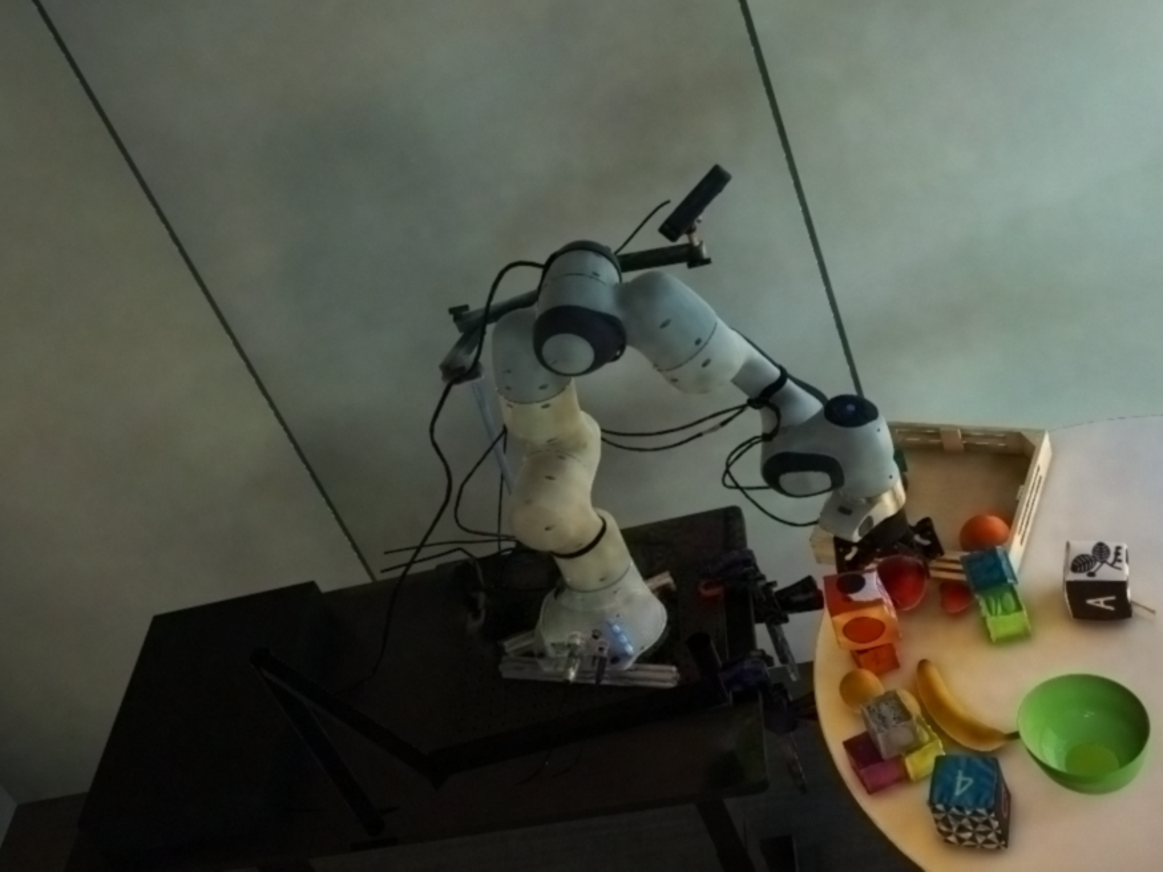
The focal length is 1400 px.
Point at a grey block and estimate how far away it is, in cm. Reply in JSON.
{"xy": [891, 713], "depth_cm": 183.2}
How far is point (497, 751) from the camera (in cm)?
165.8
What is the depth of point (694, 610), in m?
2.285
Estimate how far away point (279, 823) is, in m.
2.271
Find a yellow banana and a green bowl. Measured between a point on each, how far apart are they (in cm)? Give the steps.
Yellow banana: pixel (940, 710), depth: about 189.3 cm
Green bowl: pixel (1097, 725), depth: about 180.7 cm
Gap across the image: about 17.1 cm
Depth gap = 189.3 - 180.7 = 8.6 cm
Straight-line distance = sqrt(gap across the image^2 + depth gap^2) = sqrt(17.1^2 + 8.6^2) = 19.1 cm
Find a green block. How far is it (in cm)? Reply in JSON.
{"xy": [1012, 612], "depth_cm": 194.9}
